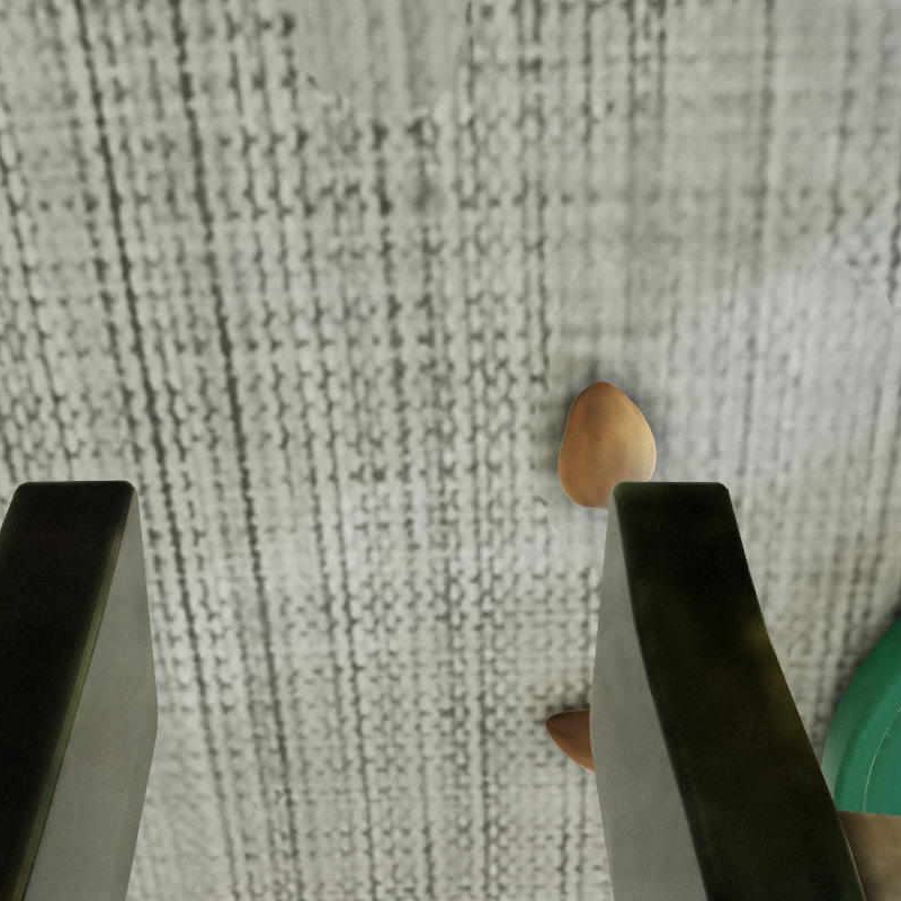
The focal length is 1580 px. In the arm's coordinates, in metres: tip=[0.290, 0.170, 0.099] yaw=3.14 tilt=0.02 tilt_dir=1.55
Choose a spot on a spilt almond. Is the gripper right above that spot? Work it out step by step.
Spilt almond: pixel (610, 429)
Going straight down, the gripper lands at: (371, 124)
Offset right in the picture ≈ 0.028 m
Offset up in the picture ≈ -0.035 m
Picture right, in the arm's axes = (cos(yaw), sin(yaw)) = (cos(3.14), sin(3.14)) = (-1.000, 0.002)
Picture up, in the arm's axes = (-sin(yaw), cos(yaw)) = (-0.002, -1.000)
Move = offset right × picture right + offset up × picture up = 0.028 × (-1.000, 0.002) + (-0.035) × (-0.002, -1.000) = (-0.028, 0.035) m
Goal = tip + move = (0.290, 0.170) + (-0.028, 0.035) = (0.262, 0.205) m
Distance to move = √((-0.028)² + 0.035²) = 0.045 m
Lined up (within 0.02 m)? 0.045 ≥ 0.02, so no
